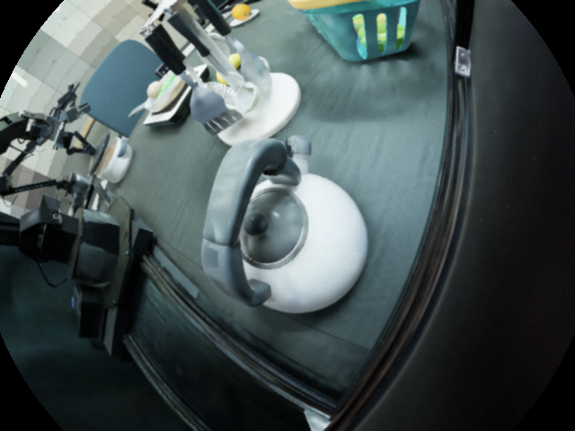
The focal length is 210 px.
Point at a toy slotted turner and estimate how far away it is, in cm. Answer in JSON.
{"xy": [205, 109], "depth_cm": 20.9}
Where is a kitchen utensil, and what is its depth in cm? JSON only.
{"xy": [248, 96], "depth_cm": 24.1}
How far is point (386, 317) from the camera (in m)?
0.158
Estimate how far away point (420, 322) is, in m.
0.144
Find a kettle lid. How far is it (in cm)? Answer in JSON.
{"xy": [262, 222], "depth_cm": 12.4}
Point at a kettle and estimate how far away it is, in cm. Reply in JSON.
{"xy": [330, 241], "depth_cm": 13.5}
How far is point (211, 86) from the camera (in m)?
0.253
